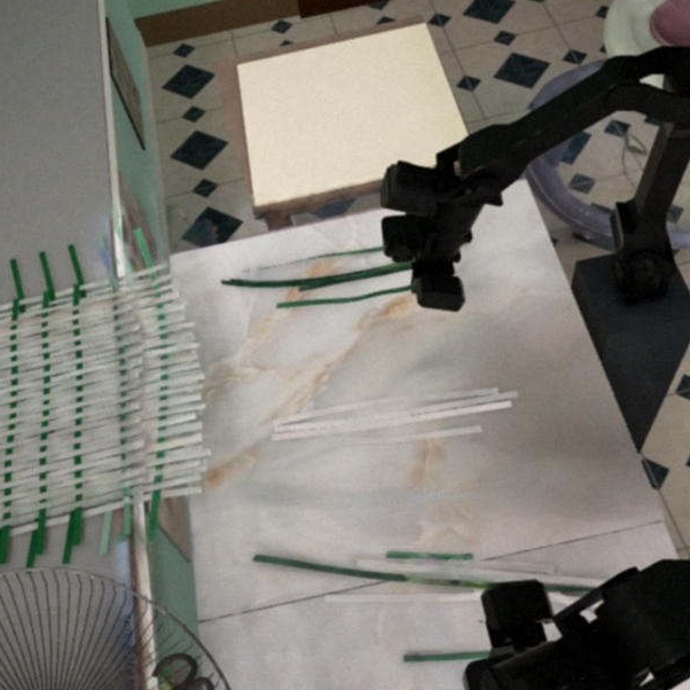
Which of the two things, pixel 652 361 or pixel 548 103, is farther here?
pixel 652 361

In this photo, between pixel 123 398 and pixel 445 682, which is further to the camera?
pixel 123 398

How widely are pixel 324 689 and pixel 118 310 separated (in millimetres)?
579

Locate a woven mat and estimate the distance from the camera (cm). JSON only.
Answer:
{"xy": [4, 511], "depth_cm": 101.9}

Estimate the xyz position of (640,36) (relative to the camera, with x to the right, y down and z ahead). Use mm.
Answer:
(630, -660, 1755)

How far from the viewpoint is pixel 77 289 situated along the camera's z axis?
120.6 cm

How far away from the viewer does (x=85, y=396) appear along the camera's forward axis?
1102mm

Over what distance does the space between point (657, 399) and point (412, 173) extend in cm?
66.7

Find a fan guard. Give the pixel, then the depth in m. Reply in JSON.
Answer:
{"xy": [191, 661], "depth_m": 0.839}

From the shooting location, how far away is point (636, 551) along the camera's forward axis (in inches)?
40.24

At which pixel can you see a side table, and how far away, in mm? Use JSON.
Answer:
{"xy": [233, 106], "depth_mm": 1640}

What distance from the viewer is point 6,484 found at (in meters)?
1.039

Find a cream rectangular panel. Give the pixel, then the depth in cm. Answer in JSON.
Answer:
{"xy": [342, 103], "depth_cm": 159.1}

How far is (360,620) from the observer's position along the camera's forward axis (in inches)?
40.05

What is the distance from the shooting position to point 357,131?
154.4 cm

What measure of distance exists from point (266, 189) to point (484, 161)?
0.605m

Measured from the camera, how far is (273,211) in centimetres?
148.0

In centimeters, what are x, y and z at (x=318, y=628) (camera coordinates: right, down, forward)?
(-3.3, 34.9, 101.8)

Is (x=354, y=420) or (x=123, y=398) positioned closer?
(x=123, y=398)

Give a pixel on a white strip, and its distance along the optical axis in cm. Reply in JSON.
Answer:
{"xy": [335, 431], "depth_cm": 115.4}

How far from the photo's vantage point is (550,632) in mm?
985

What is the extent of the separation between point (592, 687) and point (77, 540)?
2.066 ft
